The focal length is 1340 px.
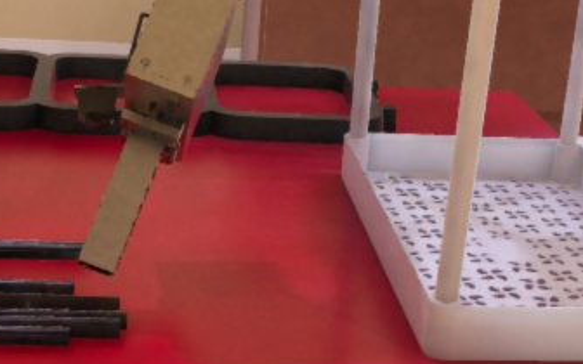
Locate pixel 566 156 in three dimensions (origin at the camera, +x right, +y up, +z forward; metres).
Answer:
(0.236, 0.022, 1.148)

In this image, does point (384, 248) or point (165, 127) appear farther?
point (384, 248)

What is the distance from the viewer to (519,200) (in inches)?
43.66

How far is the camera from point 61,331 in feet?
2.623

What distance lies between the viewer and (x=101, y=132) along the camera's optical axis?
1.197 metres

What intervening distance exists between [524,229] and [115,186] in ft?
1.170

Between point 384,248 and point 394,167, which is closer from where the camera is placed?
point 384,248

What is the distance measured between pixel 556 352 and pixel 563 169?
1.137ft

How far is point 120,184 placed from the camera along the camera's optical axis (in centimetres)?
84.4

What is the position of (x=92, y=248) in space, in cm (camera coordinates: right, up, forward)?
(-12.4, -4.2, 83.6)

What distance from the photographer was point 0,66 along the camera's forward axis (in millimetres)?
1355

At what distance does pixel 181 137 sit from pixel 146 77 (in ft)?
0.327

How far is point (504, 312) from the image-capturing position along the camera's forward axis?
81.8 cm

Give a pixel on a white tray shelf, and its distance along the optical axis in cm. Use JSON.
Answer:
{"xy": [563, 167], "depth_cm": 115.1}

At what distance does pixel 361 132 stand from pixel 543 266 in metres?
0.217

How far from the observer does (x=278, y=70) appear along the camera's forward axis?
138.9 centimetres

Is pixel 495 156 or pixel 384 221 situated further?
pixel 495 156

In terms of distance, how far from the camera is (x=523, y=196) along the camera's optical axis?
111.8cm
